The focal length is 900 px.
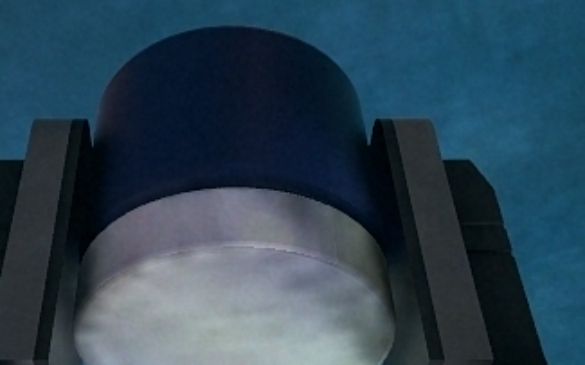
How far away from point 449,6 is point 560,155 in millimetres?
78

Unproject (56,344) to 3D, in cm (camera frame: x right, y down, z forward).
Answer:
(-2.5, 1.7, 9.7)

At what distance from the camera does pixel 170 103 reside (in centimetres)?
10.9

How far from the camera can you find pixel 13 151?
11.21 inches

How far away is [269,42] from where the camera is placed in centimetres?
11.6

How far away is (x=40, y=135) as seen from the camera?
0.367 feet

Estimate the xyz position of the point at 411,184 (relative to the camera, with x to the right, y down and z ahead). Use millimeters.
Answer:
(14, 0, 111)

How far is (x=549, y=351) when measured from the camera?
0.40 meters

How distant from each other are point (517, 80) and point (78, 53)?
0.13m

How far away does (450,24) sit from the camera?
25.6cm

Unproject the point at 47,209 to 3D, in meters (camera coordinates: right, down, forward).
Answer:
(-0.029, 0.003, 0.104)

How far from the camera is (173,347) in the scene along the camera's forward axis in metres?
0.11

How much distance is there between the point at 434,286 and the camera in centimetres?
10.1

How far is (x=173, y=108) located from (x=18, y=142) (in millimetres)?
188

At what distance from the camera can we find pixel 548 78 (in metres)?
0.28

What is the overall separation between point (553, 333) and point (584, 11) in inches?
6.80
